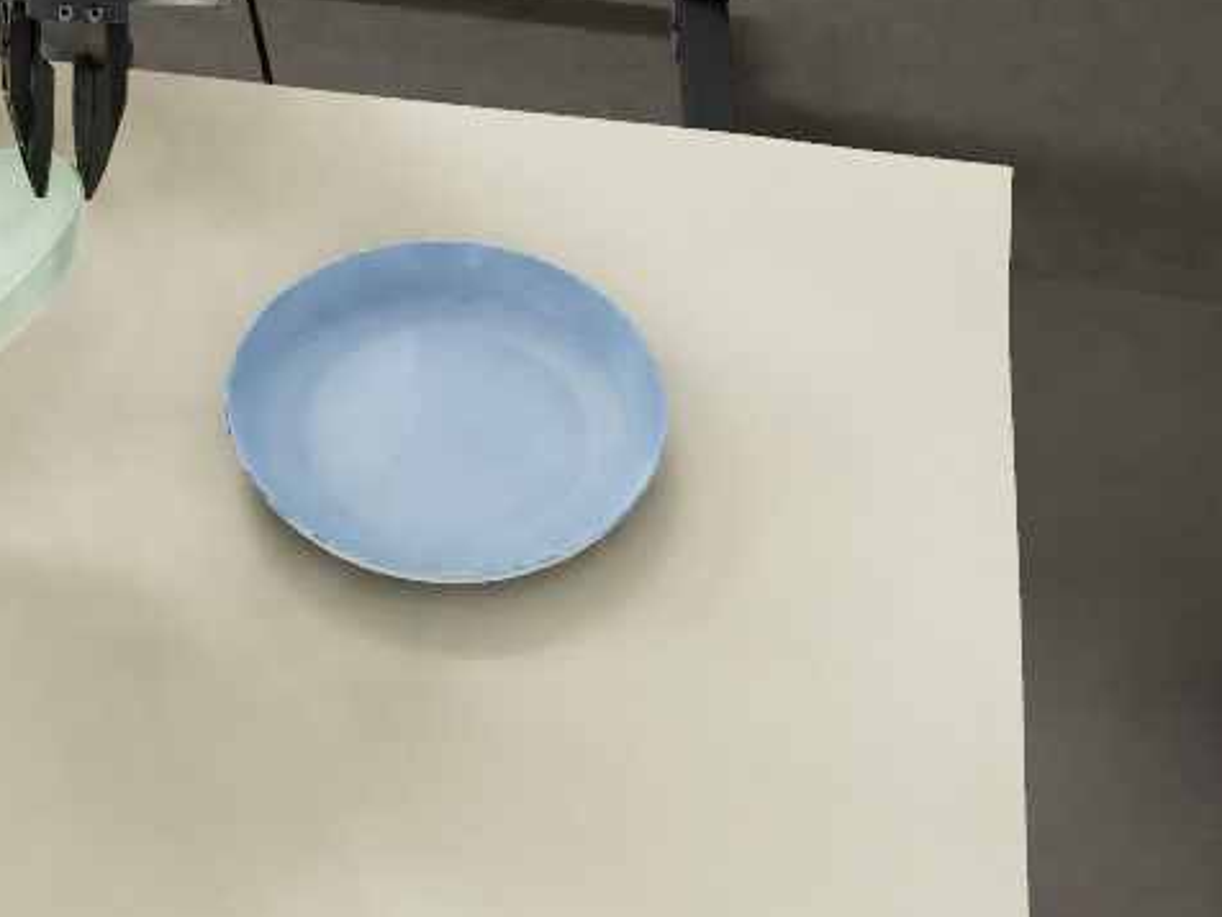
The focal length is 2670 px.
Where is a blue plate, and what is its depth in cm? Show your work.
Location: (329, 407)
Endpoints: (225, 410), (666, 410)
Size in pixels = 666 - 225 = 441 px
Physical size ≈ 19.1 cm
Depth = focal length × physical size / size in pixels = 2670 × 19.1 / 441 = 115.6 cm
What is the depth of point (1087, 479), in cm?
228.7
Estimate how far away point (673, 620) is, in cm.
116.1
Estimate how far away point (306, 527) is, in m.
1.116
